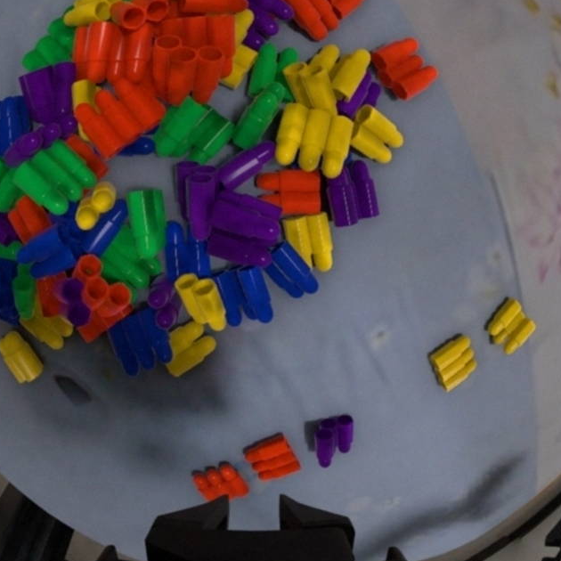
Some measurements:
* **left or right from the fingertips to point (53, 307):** left
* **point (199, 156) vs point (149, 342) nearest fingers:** point (149, 342)
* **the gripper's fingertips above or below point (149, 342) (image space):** below
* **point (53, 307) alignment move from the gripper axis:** 5.2 inches left and 4.5 inches up
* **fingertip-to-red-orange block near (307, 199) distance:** 7.3 inches
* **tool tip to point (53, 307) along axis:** 0.8 inches
